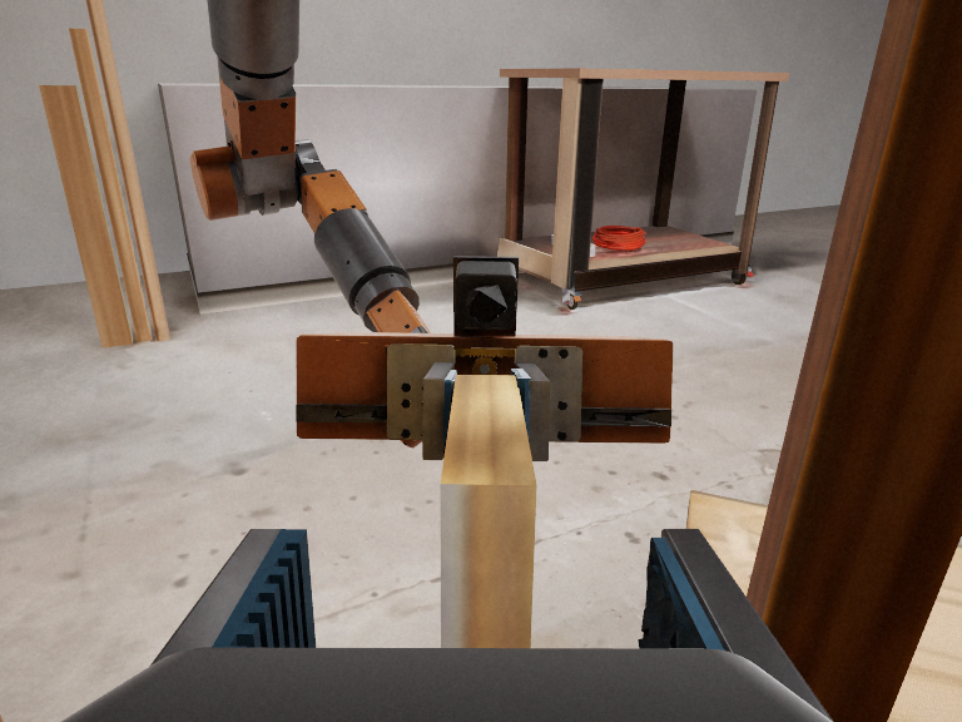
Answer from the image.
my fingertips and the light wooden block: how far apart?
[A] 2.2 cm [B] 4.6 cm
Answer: [A]
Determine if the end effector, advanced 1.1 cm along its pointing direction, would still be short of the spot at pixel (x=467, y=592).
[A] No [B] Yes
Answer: [B]
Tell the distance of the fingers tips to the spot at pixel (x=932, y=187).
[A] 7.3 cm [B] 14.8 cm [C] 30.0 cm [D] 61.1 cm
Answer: [B]
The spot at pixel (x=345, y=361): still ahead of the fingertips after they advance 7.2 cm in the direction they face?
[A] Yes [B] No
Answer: [A]
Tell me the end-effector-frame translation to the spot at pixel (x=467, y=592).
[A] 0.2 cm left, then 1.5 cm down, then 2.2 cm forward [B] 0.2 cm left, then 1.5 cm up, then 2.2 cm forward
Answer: [A]
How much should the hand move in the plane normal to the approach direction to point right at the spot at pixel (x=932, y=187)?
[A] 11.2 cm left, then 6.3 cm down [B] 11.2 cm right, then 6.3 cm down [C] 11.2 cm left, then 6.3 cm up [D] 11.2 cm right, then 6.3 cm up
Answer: [D]
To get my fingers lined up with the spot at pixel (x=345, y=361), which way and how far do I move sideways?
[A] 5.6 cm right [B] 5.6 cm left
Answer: [B]
